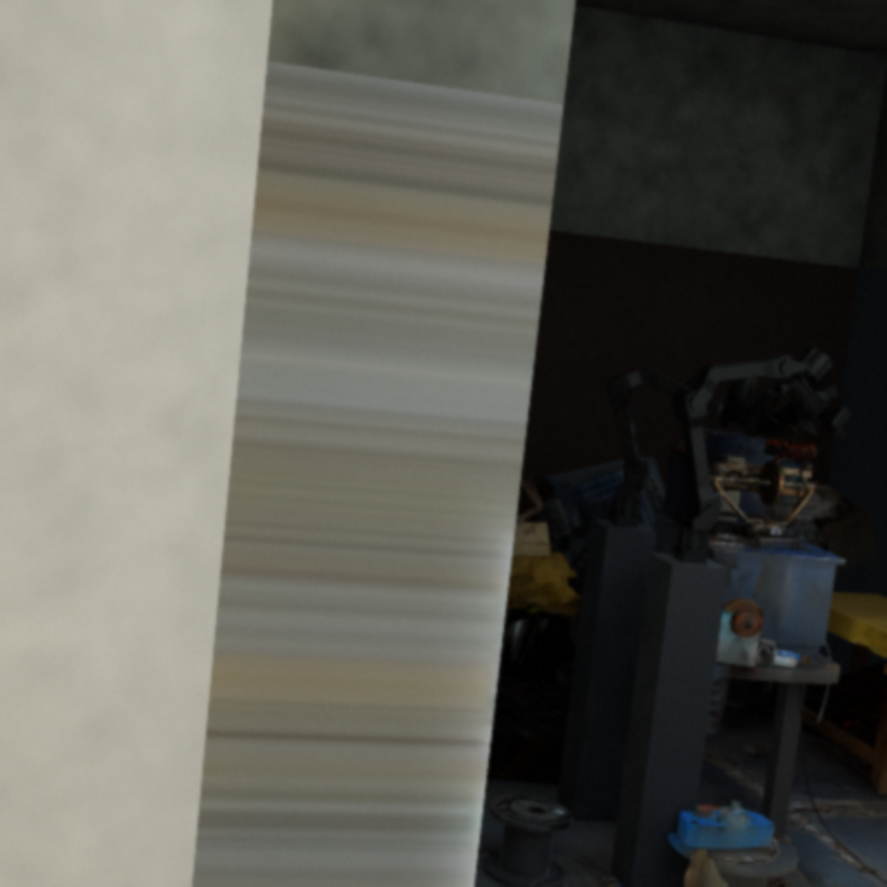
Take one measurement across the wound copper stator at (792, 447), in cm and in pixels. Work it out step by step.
Actual size: about 12.9 cm
Endpoints: (764, 447), (815, 447)
Size in pixels = 815 - 764 = 51 px
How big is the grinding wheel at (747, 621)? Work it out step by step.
Actual size: about 9.7 cm
Endpoints: (736, 599), (754, 635)
Size in pixels = sqrt((754 - 736)^2 + (635 - 599)^2) = 40 px
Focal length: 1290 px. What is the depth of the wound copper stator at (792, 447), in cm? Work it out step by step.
Distance from the camera = focal length * actual size / size in pixels = 1290 * 12.9 / 51 = 326.3 cm
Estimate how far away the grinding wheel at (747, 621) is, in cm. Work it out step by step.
Distance from the camera = focal length * actual size / size in pixels = 1290 * 9.7 / 40 = 312.8 cm
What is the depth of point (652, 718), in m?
3.034
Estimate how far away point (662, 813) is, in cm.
306.5
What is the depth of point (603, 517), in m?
4.615
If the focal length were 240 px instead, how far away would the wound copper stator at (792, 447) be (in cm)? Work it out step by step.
Distance from the camera = focal length * actual size / size in pixels = 240 * 12.9 / 51 = 60.7 cm
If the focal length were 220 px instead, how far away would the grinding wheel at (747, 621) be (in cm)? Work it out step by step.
Distance from the camera = focal length * actual size / size in pixels = 220 * 9.7 / 40 = 53.4 cm
